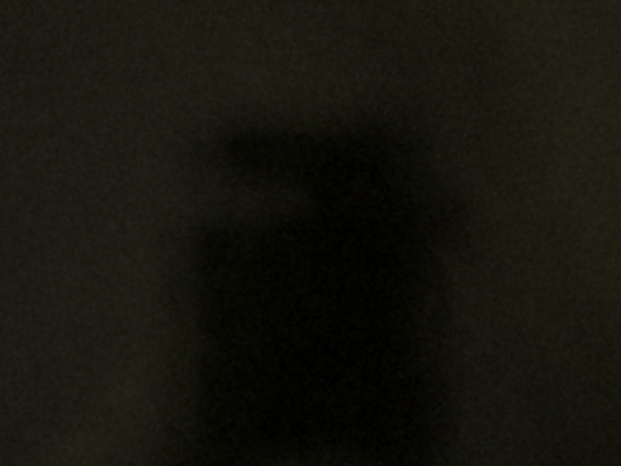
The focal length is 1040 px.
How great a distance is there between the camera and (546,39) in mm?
226

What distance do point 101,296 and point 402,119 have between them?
7.7 centimetres

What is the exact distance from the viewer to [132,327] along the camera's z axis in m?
0.23

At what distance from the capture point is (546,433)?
23.4cm

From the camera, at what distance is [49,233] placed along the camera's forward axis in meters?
0.23

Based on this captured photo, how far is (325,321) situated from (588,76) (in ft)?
0.26

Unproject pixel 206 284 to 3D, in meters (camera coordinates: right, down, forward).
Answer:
(-0.023, 0.011, 0.230)

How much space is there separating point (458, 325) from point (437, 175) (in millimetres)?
33

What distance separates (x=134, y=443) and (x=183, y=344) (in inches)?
1.00

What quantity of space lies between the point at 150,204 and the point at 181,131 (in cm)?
1.8

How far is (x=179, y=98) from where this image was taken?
0.744 ft

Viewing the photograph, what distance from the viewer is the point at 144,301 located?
230 millimetres

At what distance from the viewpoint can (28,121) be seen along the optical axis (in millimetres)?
227

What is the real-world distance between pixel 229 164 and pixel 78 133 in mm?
34

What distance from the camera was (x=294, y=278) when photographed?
9.06 inches

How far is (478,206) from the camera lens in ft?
0.75

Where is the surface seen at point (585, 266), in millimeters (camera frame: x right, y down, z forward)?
(60, 7, 231)

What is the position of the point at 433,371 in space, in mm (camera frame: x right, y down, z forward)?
(27, 31, 232)
